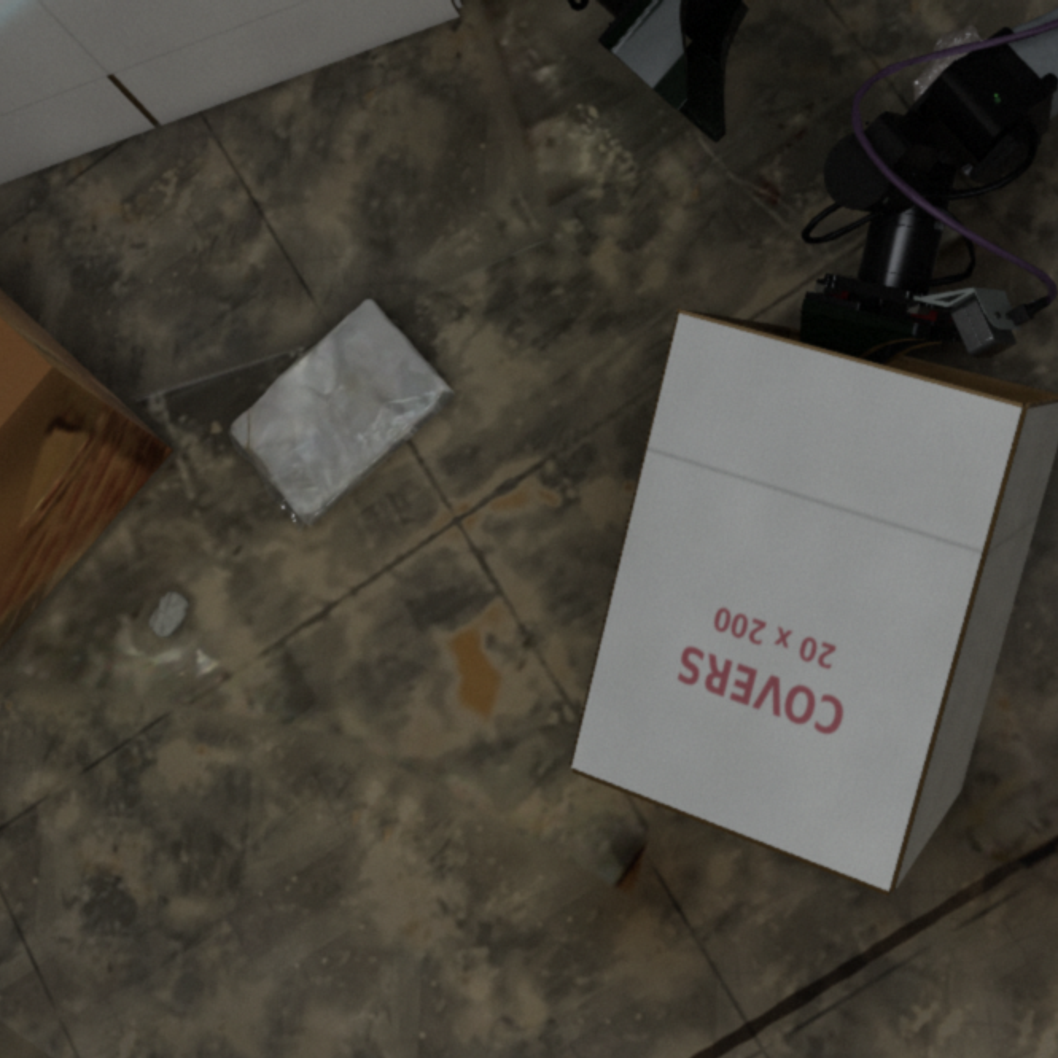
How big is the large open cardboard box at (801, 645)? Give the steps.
Real span ≈ 37.7 cm
Endpoints: (752, 843), (872, 361)
Apparent span = √((872 − 752)² + (843 − 361)²) = 497 px
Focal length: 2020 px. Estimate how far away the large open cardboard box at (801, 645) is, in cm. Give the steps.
Depth = focal length × real span / apparent span = 2020 × 37.7 / 497 = 153.2 cm
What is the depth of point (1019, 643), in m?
1.889
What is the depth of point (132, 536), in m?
2.215
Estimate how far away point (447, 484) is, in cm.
210.9
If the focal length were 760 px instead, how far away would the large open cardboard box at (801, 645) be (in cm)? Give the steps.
Depth = focal length × real span / apparent span = 760 × 37.7 / 497 = 57.6 cm
